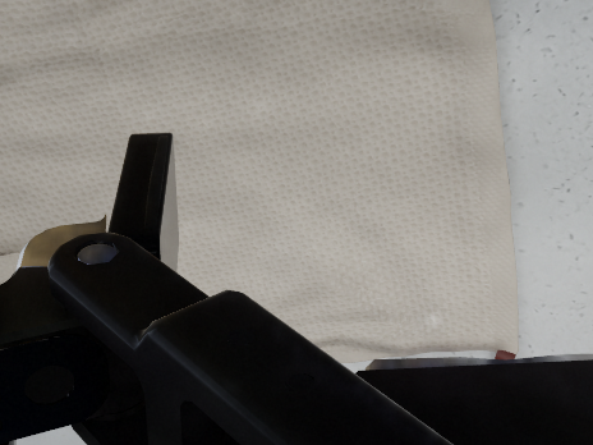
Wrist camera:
How far back from the lens is point x=160, y=47? Answer in centimetres. Roughly is fine. Format: JSON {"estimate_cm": 47}
Tell me the depth offset from point x=394, y=434 to point x=431, y=78. Answer in centimetres. Roughly is fine. Format: JSON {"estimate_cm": 38}
Can you tell me which is farther away, point x=536, y=281 or point x=159, y=359? Format: JSON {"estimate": "point x=536, y=281"}
Estimate the distance that separates point x=524, y=146 and point x=307, y=306. Answer in centimetres. Roughly is fine. Format: JSON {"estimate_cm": 16}
What is the distance between the camera and point x=307, y=306? Answer in centimetres. Roughly is fine. Format: JSON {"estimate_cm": 56}
How far is it from point x=160, y=47 over to point x=536, y=281? Answer in centimetres. Roughly is fine. Format: JSON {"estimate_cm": 25}
Checking: how far is point x=524, y=146 from my camera right now? Answer in centimetres. Roughly is fine. Format: JSON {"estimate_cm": 48}
